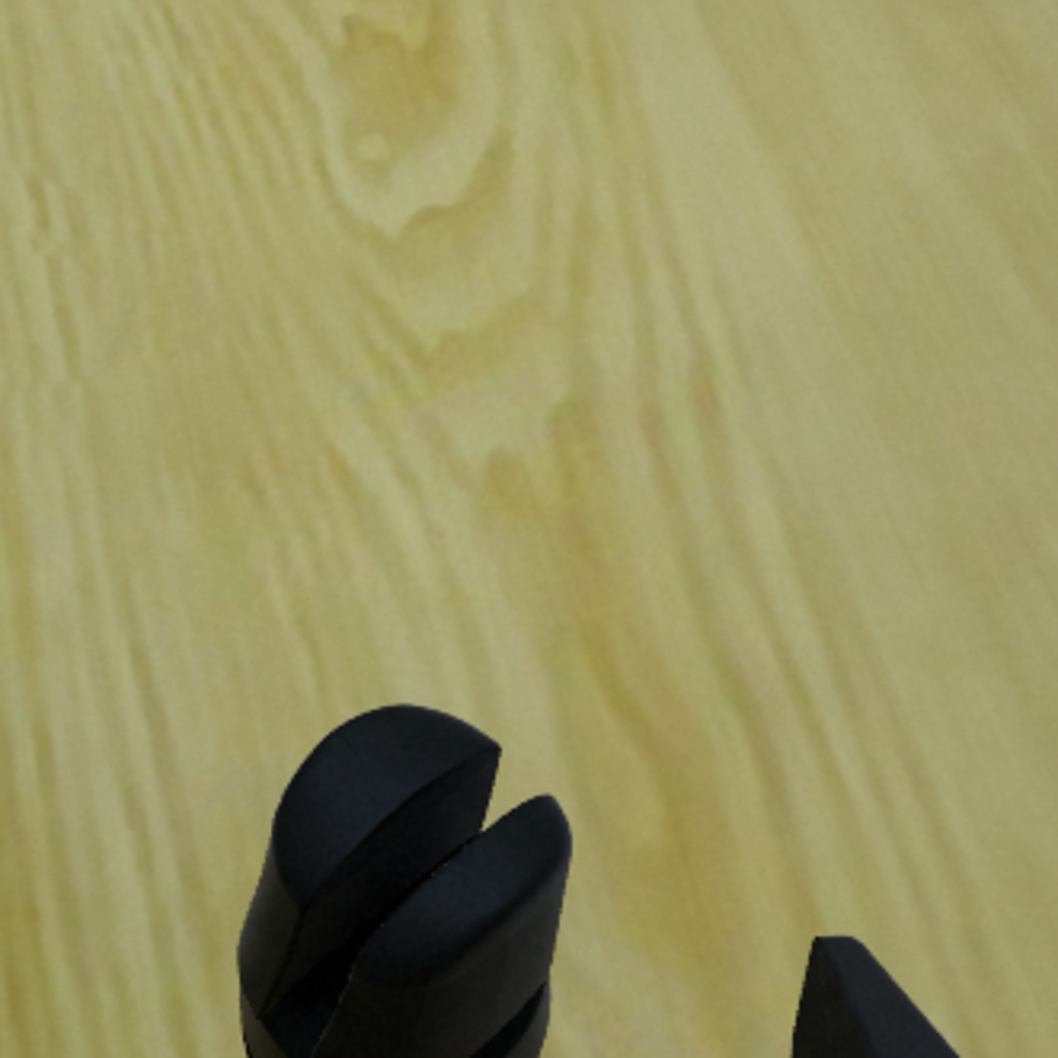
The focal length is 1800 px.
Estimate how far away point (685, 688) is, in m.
0.345
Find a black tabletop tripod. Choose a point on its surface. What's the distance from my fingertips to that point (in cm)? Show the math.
Where the fingertips would meet: pixel (390, 986), depth ~ 13.6 cm
Black tabletop tripod: pixel (372, 867), depth ~ 12.0 cm
Ahead = object depth - fingertip depth = 12.0 - 13.6 = -1.6 cm
Right of the fingertips ~ -0.1 cm
Down from the fingertips ~ -1.2 cm
Straight-line distance = sqrt(ahead**2 + right**2 + down**2) = sqrt((-1.6)**2 + (-0.1)**2 + (-1.2)**2) = 2.0 cm
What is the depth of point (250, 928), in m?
0.127
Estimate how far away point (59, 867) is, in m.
0.326
